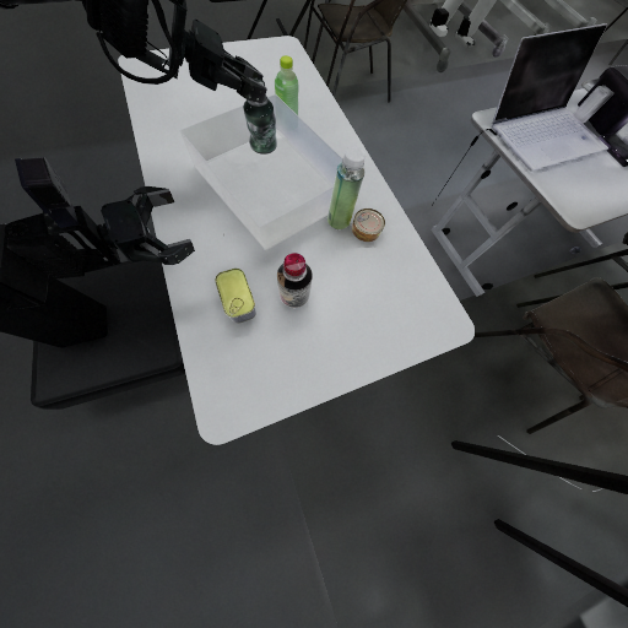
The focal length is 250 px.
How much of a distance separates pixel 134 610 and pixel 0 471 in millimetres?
781

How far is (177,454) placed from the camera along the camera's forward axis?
111.1cm

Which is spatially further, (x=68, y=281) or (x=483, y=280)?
(x=483, y=280)

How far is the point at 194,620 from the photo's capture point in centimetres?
93.2

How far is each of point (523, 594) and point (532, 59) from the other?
1.983 metres

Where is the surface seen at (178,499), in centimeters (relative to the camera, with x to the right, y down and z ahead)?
(-56.3, 77.2, 105.5)

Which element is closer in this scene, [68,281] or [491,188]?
[68,281]

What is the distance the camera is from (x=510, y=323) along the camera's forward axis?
1436mm

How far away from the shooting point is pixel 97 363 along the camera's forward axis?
1.004 m

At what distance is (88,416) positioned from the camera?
1142 millimetres

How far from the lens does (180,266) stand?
558 millimetres

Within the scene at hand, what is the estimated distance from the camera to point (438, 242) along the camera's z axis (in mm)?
1602

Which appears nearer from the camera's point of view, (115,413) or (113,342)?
(113,342)

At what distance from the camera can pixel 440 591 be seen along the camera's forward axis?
100.4 centimetres

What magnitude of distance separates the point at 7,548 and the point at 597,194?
2.519 meters

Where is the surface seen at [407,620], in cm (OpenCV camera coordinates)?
(35.8, 116.7, 96.9)

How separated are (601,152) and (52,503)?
8.354 ft
